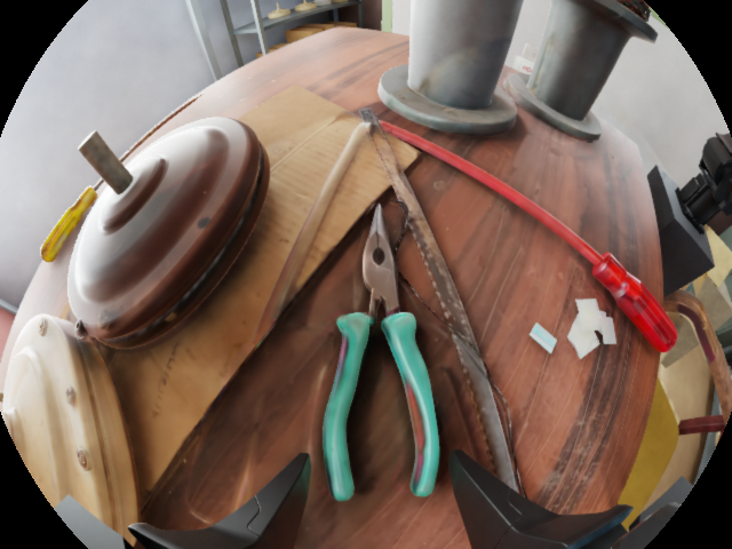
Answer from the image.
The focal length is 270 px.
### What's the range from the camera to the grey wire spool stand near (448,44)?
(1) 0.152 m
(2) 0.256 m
1

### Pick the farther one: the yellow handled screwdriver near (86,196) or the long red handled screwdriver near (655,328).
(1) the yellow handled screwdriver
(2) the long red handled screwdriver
1

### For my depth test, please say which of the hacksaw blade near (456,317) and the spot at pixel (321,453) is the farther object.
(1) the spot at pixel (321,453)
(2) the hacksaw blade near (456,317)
2

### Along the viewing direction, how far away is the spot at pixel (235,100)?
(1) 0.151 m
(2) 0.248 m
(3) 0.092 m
2

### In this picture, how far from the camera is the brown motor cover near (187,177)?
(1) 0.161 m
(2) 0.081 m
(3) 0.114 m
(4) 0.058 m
3

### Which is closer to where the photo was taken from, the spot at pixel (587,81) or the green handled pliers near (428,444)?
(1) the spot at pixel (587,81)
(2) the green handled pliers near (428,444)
2

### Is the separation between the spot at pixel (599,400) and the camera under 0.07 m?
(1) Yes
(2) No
2

